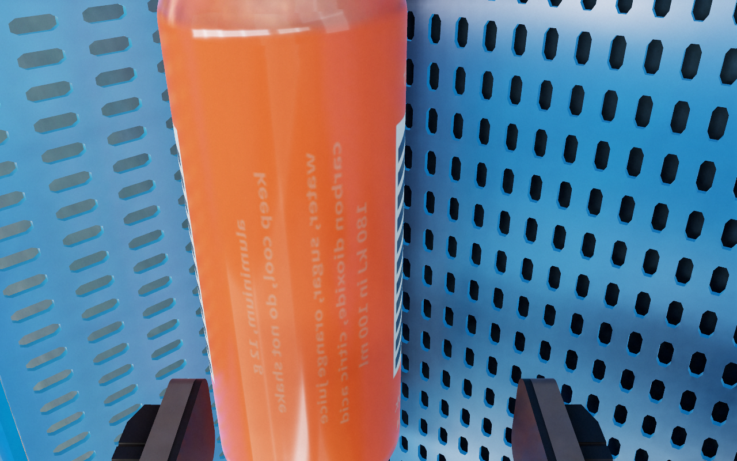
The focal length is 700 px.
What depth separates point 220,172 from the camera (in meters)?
0.155

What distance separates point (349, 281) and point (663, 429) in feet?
0.303

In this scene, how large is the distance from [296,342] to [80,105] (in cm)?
7.8

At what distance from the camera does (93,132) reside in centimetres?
17.4

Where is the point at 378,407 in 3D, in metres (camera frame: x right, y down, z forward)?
(0.003, 0.050, 0.197)

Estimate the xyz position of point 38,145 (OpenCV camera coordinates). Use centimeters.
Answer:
(-7.8, -2.0, 16.6)

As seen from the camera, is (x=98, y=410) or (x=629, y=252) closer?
(x=629, y=252)

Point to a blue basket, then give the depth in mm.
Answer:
(558,70), 161 mm

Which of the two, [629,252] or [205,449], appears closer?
[205,449]

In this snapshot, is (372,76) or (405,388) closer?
(372,76)

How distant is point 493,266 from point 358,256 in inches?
1.79

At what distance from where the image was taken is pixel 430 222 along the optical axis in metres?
0.200

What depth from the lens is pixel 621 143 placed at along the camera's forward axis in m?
0.160

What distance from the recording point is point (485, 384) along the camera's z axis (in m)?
0.213

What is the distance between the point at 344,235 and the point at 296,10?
0.170ft

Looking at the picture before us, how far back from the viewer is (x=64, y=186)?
0.317 meters

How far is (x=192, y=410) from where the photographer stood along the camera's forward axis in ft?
0.445

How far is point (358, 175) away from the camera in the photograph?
158 millimetres
